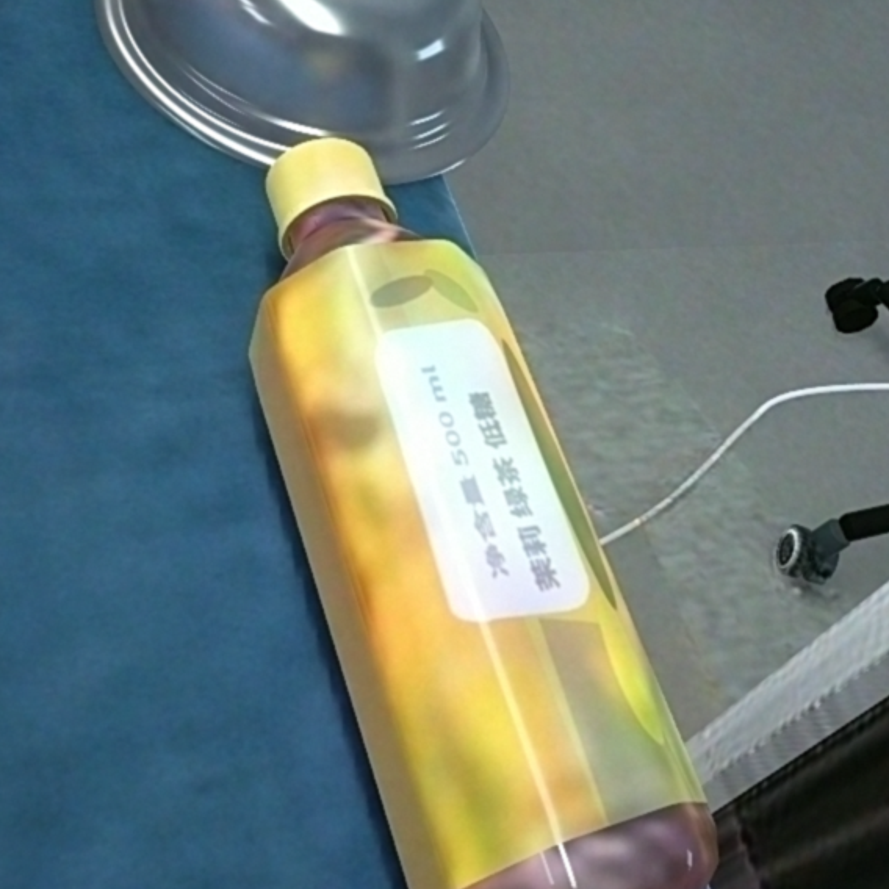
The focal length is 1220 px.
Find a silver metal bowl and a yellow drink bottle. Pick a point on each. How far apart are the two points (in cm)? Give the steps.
Silver metal bowl: pixel (255, 21), depth ≈ 35.2 cm
Yellow drink bottle: pixel (465, 694), depth ≈ 24.2 cm
Difference in the image plane ≈ 18.6 cm
Depth difference = 35.2 - 24.2 = 11.0 cm
Total distance = √(difference in the image plane² + depth difference²) = √(18.6² + 11.0²) = 21.6 cm
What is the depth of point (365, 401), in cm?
27.0
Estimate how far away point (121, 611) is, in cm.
28.2
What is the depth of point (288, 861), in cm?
26.7
